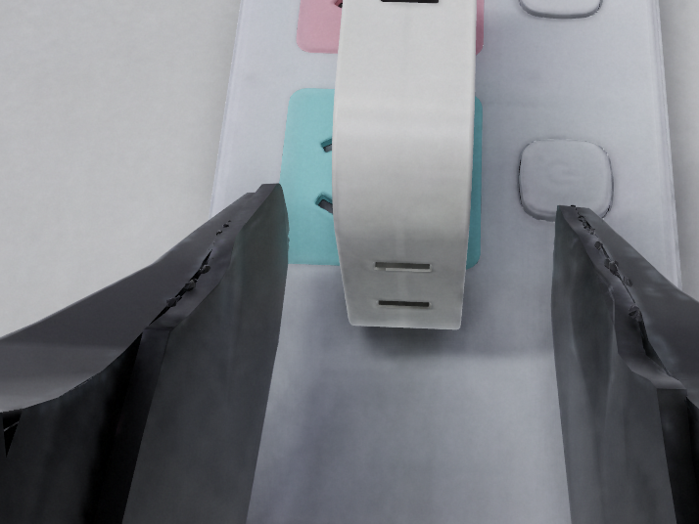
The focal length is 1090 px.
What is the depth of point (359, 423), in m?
0.165
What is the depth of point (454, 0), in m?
0.132
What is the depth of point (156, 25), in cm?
24.0
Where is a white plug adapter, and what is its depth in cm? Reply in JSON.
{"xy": [378, 212], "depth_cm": 12.9}
